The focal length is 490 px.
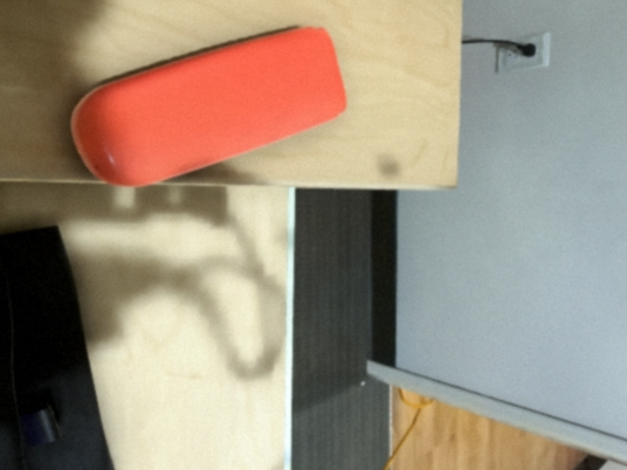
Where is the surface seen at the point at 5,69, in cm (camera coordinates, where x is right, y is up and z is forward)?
(-9.5, 5.2, 16.1)

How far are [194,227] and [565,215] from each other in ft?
3.01

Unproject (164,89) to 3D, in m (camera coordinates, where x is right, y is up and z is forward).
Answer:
(-0.051, 0.051, 0.176)

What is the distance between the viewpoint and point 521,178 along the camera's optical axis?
3.449 feet

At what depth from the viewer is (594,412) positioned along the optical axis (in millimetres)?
952

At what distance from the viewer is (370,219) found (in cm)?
139.1

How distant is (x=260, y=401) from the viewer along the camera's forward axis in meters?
0.32

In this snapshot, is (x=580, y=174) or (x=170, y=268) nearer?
(x=170, y=268)

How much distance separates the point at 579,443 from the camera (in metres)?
0.97

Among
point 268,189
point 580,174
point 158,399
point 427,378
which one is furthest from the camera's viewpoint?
point 427,378

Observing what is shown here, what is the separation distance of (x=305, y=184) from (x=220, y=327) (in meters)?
0.11

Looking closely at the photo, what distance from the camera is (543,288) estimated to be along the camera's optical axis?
1.02 meters

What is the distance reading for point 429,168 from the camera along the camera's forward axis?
311 mm

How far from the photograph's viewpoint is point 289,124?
0.21 metres

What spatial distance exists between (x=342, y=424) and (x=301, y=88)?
131.3 cm

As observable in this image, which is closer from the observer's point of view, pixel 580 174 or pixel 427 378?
pixel 580 174

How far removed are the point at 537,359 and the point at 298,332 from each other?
1.873 feet
